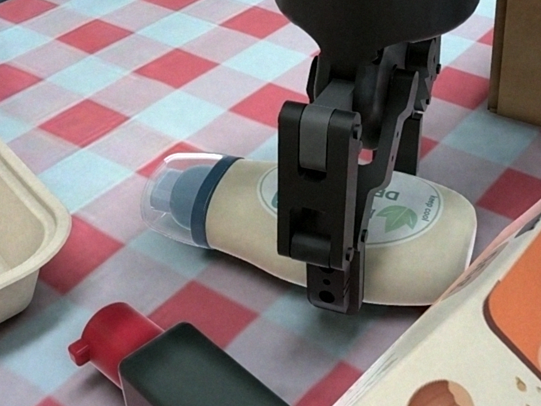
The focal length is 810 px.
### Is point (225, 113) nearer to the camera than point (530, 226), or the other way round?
point (530, 226)

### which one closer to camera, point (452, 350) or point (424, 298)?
point (452, 350)

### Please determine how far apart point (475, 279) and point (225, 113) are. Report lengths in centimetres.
25.9 cm

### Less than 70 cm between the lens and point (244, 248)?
yes

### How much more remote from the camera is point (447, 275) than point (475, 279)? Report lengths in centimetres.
7.4 cm

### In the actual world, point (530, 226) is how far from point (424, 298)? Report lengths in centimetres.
7.7 cm

